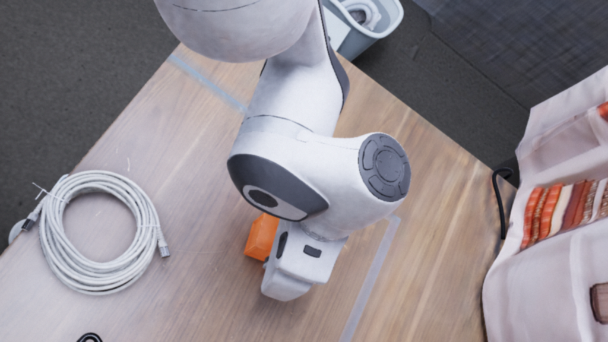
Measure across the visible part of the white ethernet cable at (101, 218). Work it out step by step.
Real span: about 15.0 cm
Edge pixels: (45, 259), (142, 190)
Apparent span = sqrt((142 - 45)^2 + (259 - 190)^2) = 119 px
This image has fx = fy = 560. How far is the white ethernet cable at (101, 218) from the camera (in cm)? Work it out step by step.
Depth = focal length * real span / apparent span = 560 * 15.0 / 119 = 70.6 cm
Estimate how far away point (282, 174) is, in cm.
53.8
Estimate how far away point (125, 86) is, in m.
1.78
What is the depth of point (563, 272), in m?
0.82
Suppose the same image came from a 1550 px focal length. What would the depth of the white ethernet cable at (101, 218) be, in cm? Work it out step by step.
Depth = focal length * real span / apparent span = 1550 * 15.0 / 119 = 195.4 cm
